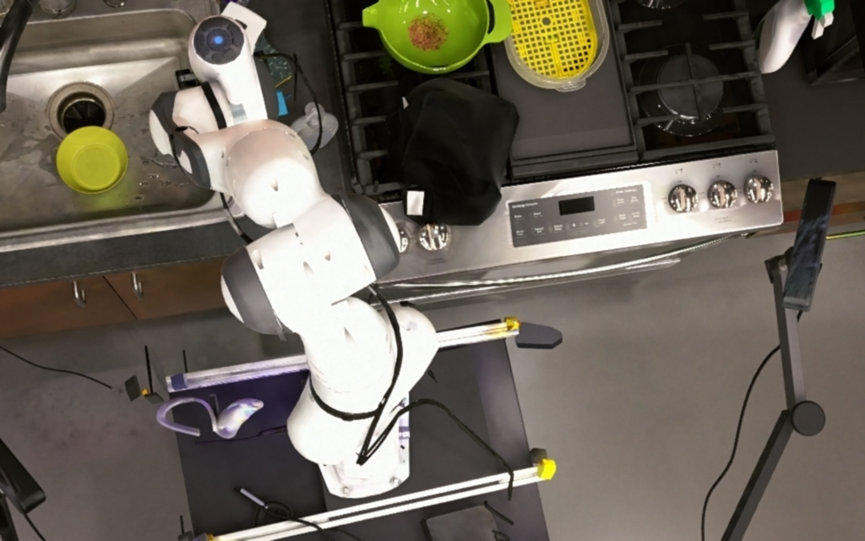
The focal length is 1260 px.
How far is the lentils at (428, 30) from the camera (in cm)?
225.5
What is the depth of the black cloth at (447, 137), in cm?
211.1
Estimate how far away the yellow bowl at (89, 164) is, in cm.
224.6
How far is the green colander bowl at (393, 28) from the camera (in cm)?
213.7
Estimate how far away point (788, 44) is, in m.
2.214
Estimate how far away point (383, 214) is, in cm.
148.1
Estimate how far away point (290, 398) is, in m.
2.122
